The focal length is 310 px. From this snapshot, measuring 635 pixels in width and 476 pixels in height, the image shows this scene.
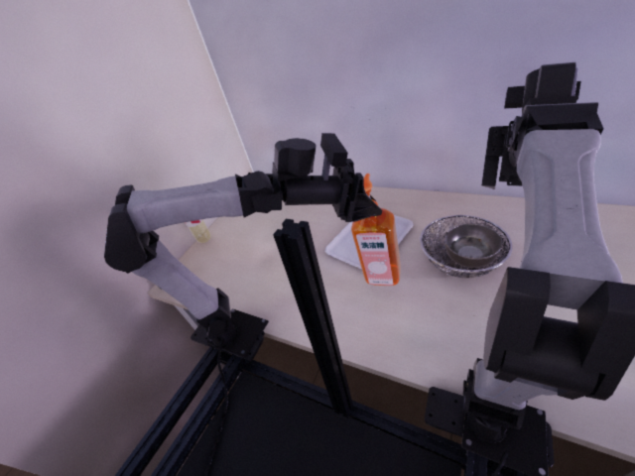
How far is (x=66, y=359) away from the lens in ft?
2.76

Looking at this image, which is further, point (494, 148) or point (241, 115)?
point (241, 115)

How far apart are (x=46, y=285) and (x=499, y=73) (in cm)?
127.9

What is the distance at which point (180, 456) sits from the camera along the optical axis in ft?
2.03

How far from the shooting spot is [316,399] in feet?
2.24

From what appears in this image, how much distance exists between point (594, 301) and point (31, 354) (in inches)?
43.04

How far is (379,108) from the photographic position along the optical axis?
3.302ft

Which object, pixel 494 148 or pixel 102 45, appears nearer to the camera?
pixel 494 148

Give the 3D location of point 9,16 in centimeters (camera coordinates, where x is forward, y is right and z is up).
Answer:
(64.3, -64.9, 46.8)

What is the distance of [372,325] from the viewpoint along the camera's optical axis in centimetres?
78.5

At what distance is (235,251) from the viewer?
3.604 ft

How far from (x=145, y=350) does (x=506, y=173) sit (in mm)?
1164

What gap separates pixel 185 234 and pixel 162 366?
0.49m

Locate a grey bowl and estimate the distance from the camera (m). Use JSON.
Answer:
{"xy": [460, 238], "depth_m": 0.893}

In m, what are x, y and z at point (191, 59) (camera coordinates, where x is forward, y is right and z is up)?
(1.061, -0.431, 0.612)

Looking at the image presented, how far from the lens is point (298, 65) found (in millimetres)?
1017

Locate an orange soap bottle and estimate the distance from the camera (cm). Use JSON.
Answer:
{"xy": [376, 243], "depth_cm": 68.5}

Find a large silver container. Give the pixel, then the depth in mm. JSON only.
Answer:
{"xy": [437, 264], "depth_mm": 807}

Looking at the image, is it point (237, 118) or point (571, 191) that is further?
point (237, 118)

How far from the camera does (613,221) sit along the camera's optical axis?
87.9cm
